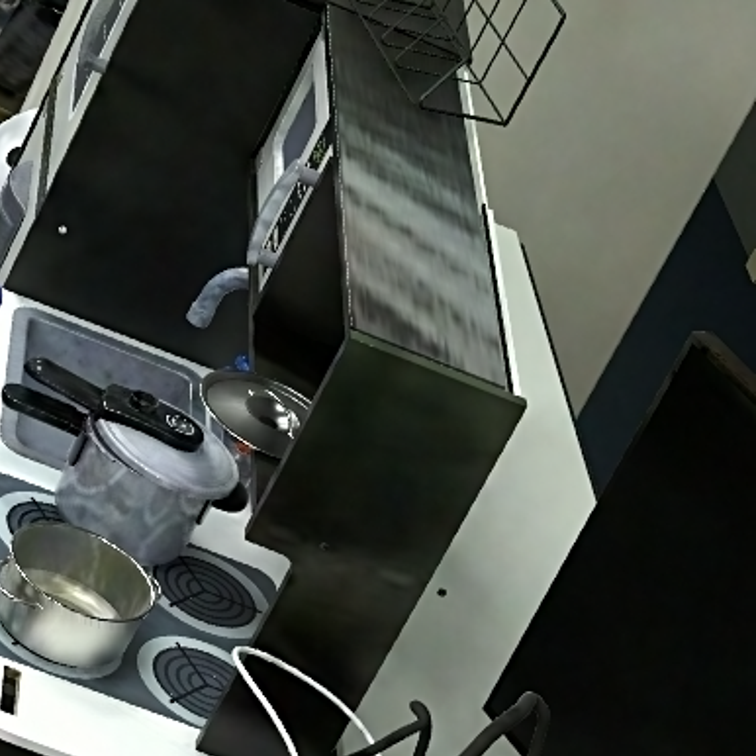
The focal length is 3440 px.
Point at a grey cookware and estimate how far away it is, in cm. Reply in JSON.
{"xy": [143, 418], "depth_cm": 275.7}
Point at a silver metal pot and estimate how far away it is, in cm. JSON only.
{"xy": [91, 610], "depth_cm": 269.7}
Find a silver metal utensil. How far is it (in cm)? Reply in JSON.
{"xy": [234, 406], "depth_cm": 260.5}
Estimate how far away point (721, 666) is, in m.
2.559
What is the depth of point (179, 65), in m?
2.971
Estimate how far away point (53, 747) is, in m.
2.524
